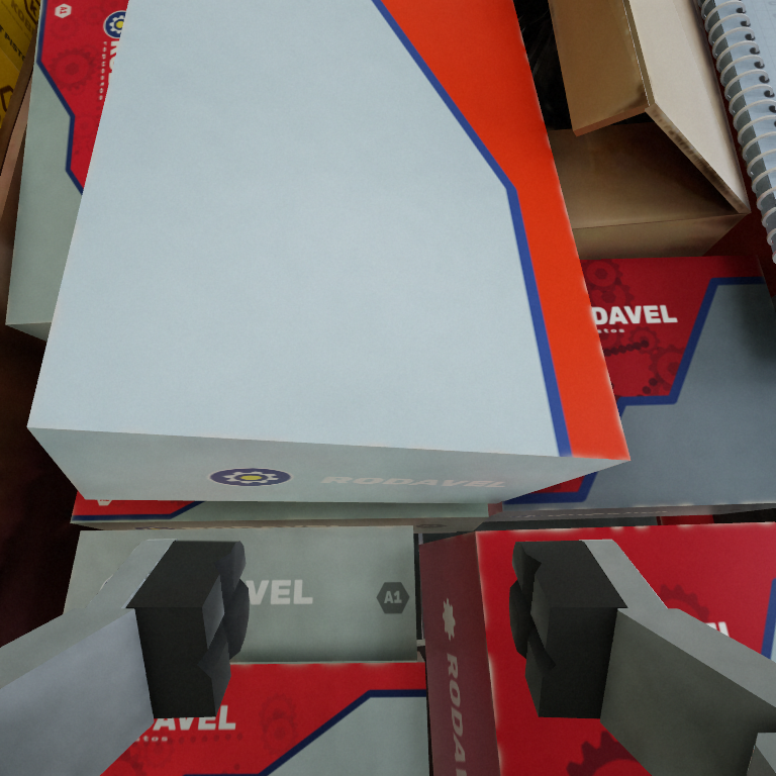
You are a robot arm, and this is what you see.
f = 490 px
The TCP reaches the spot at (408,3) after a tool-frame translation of 0.01 m to the right, 0.13 m up and 0.12 m forward.
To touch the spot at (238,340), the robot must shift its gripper 0.03 m to the left, 0.03 m up and 0.02 m forward.
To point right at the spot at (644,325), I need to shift 0.10 m to the right and 0.02 m up.
